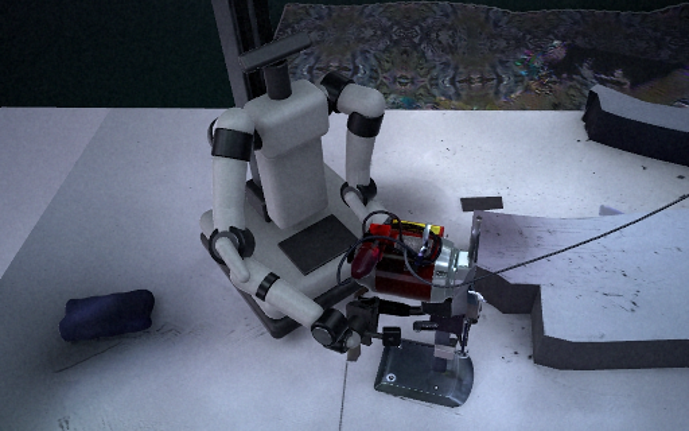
**How far into the scene is the surface at (89, 267), counting from the camera (feet)?**
Roughly 6.4 feet

**What's the z-distance of the long curved block at (651, 123) from the camera (feet)?**
Roughly 6.8 feet

**Which sits in front relative to the camera, the surface at (128, 402) or the surface at (423, 151)?**
The surface at (128, 402)

**does the surface at (433, 415) exceed 10 feet in distance from the camera**
No

